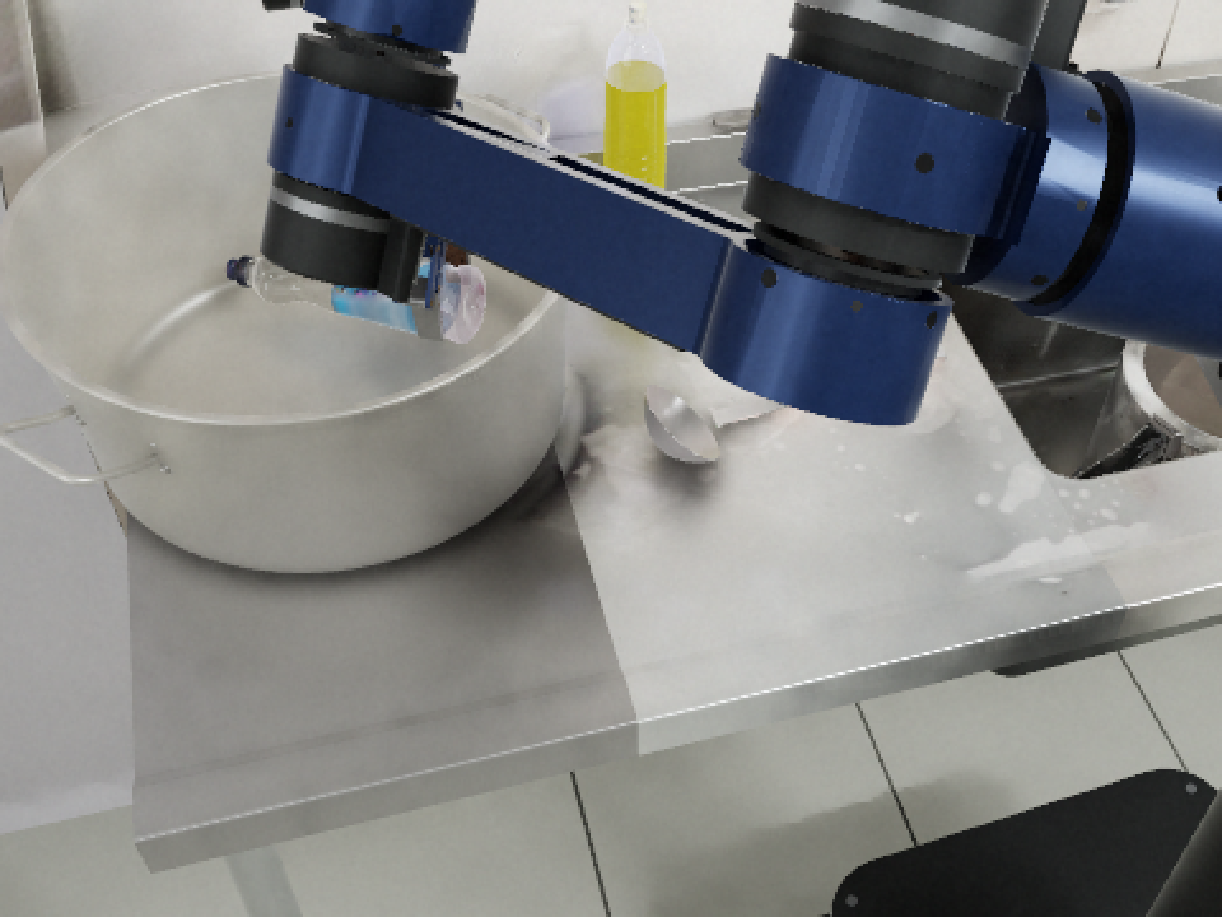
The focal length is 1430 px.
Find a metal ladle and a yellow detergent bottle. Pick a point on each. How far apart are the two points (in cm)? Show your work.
Metal ladle: pixel (683, 431), depth ≈ 122.4 cm
Yellow detergent bottle: pixel (642, 100), depth ≈ 126.1 cm
Offset in the image plane ≈ 29.4 cm
Depth offset = 126.1 - 122.4 = 3.7 cm
Straight-line distance = √(offset in the image plane² + depth offset²) = √(29.4² + 3.7²) = 29.6 cm
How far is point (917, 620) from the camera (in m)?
1.10
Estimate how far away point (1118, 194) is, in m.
0.51
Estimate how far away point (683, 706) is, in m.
1.03
